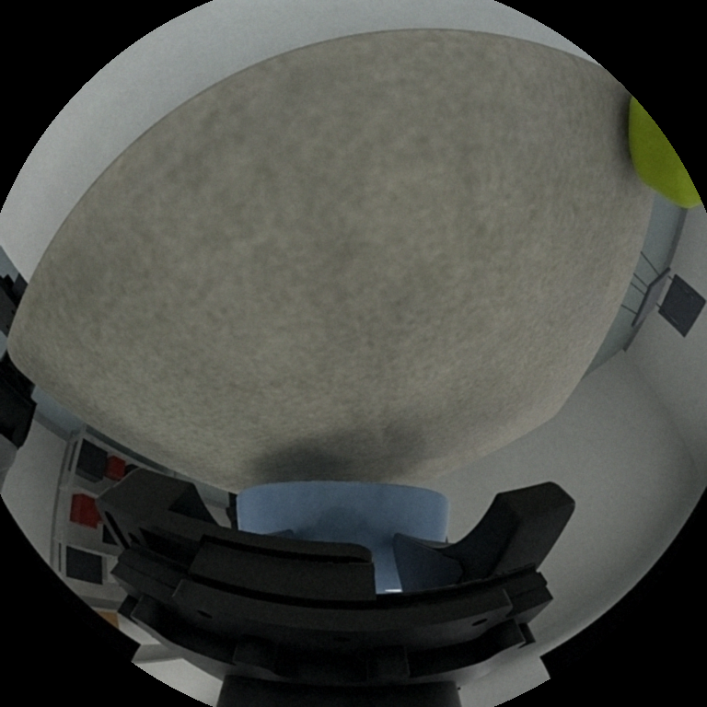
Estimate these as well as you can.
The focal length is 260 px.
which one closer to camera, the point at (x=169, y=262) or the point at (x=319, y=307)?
The nearer one is the point at (x=169, y=262).
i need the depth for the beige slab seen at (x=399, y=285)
It's about 104 mm away.
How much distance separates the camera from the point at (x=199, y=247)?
72 mm, roughly.
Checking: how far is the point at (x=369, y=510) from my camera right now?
I'd say 141 mm.
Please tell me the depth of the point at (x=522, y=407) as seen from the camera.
262 mm, roughly.
